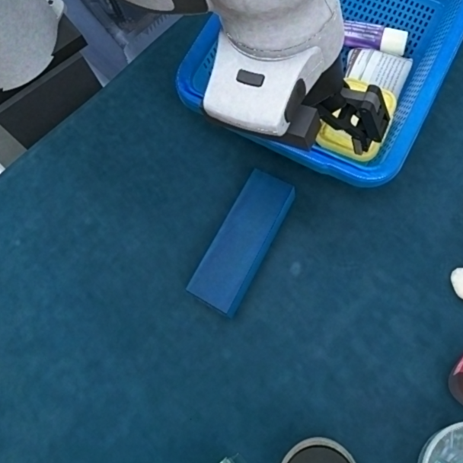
**How long is the blue box near [231, 262] in actual size?**
About 16.0 cm.

**Do you know how wide the blue box near [231, 262] is?**
About 6.0 cm.

**Camera-to-blue box near [231, 262] range?**
About 68.6 cm.

